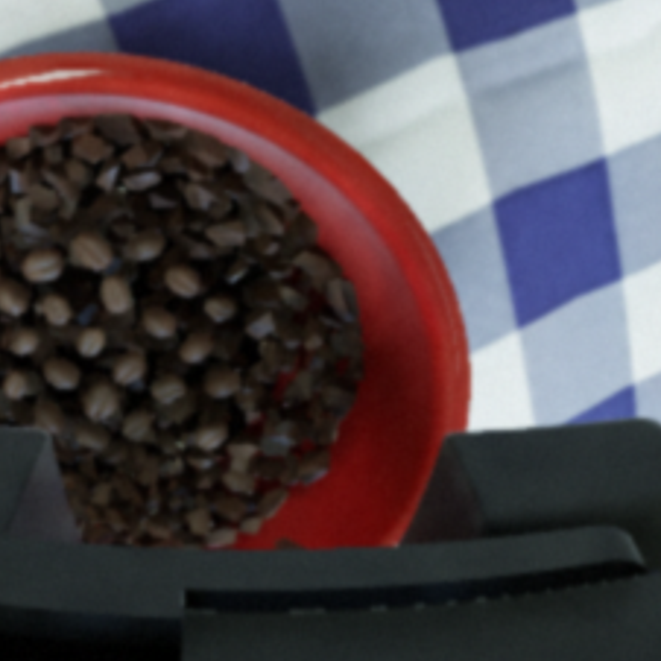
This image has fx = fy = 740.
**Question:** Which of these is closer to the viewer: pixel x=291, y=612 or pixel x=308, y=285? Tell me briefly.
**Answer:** I'd say pixel x=291, y=612.

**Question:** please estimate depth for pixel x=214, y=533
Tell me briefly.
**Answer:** Maybe 20.8 cm.

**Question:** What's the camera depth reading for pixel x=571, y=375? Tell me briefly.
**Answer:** About 24.0 cm from the camera.

